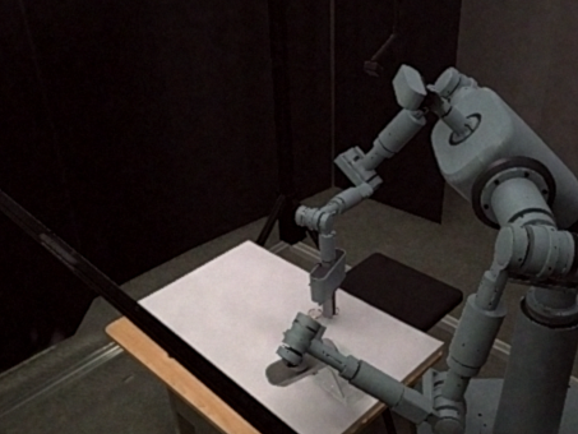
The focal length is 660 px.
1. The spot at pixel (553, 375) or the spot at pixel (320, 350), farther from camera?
the spot at pixel (553, 375)
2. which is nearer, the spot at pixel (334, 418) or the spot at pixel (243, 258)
the spot at pixel (334, 418)
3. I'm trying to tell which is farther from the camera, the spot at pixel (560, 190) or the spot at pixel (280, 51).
the spot at pixel (280, 51)
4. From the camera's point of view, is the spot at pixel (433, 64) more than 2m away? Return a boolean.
true
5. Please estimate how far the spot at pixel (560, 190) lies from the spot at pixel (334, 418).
0.74m
